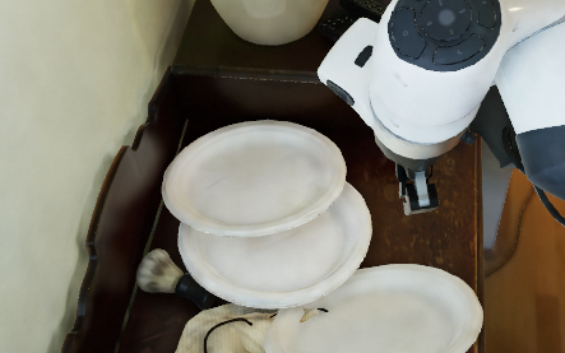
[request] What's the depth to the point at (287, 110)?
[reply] That's 121 cm.
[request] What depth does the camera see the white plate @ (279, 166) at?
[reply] About 115 cm.
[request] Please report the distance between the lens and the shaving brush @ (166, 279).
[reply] The camera is 103 cm from the shaving brush @ (166, 279).
